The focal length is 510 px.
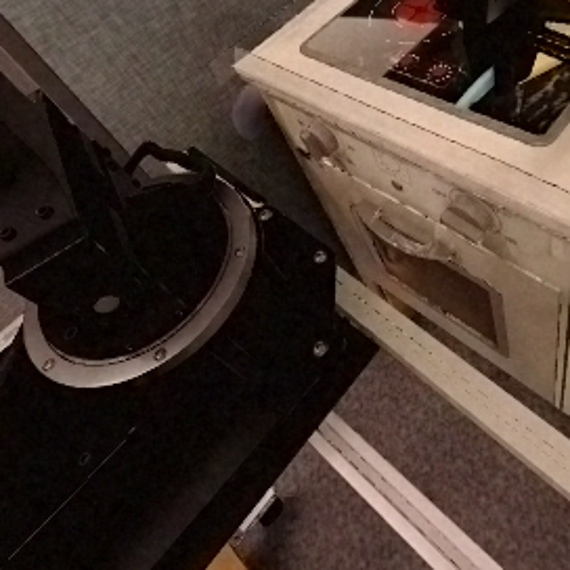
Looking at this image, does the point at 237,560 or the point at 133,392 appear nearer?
the point at 133,392

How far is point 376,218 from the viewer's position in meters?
0.538

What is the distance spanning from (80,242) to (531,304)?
40.0 centimetres

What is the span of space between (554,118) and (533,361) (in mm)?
328

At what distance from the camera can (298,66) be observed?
1.560 ft

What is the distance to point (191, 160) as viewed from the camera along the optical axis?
0.273m

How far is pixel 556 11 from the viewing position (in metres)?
0.210

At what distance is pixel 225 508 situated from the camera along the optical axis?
305 mm

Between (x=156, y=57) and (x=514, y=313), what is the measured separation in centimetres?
46.0

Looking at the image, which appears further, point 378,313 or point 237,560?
point 237,560

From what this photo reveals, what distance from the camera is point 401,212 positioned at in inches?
20.01

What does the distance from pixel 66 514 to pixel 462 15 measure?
28.4cm

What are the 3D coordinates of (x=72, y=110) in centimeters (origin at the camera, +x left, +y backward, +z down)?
(19.9, -53.2, -18.1)

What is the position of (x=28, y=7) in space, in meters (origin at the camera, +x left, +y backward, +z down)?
(0.216, -0.460, -0.248)

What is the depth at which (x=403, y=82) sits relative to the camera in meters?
0.404

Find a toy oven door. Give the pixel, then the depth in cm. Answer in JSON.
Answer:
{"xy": [382, 242], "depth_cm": 64.1}

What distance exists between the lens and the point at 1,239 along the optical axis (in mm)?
183
